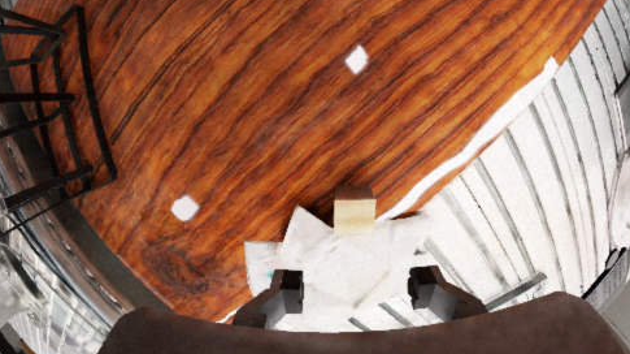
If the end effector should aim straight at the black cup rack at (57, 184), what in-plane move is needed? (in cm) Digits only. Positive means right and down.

-24.6, -3.8

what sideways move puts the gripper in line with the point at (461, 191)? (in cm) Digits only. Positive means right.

+10.4

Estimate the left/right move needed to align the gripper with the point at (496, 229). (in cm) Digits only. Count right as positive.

+15.7

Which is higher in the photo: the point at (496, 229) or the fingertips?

the point at (496, 229)

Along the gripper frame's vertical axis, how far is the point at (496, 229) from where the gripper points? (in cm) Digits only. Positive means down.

+3.6

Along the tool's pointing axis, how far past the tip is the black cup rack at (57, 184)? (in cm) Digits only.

1.9

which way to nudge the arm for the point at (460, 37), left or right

right

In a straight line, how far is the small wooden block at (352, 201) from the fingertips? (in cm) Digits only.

6.3

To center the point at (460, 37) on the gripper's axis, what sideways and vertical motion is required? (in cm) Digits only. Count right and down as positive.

+9.1, -14.1

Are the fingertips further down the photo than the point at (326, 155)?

yes

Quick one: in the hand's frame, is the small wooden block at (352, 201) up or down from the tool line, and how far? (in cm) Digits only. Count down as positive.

-1.7

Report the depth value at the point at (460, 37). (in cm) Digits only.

18.1

